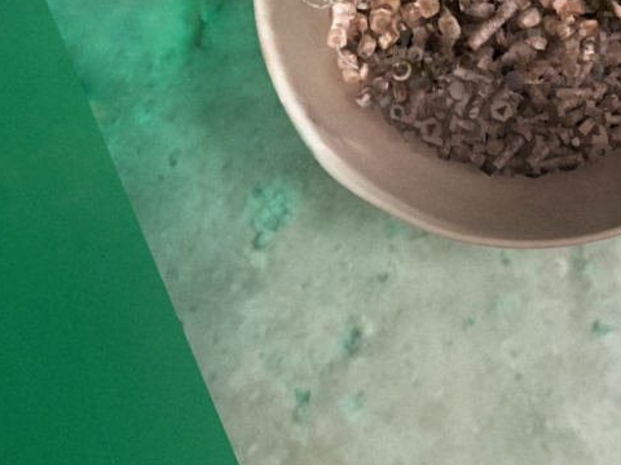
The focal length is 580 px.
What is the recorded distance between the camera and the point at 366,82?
40.5 centimetres

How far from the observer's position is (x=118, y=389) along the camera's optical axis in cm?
16.8

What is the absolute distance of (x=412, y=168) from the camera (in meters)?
0.376

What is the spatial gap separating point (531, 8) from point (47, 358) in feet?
1.119

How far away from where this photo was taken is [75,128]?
0.219 metres

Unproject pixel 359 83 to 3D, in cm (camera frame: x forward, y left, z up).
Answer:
(40.2, -3.5, 10.7)

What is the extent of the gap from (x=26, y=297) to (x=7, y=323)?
1.1 centimetres

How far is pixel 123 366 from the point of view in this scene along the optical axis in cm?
17.5

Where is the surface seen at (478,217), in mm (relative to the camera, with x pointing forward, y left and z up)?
(329, -98, 9)

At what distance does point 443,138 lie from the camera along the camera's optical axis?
1.198 feet

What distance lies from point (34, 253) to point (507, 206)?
27.4 centimetres

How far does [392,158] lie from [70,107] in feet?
0.693

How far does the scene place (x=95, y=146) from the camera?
227 mm

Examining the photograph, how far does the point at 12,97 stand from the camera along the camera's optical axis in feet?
0.620

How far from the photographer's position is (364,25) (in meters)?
0.373

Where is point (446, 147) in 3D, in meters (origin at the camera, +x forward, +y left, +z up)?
(0.361, -0.088, 0.055)

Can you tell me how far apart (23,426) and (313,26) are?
317 mm
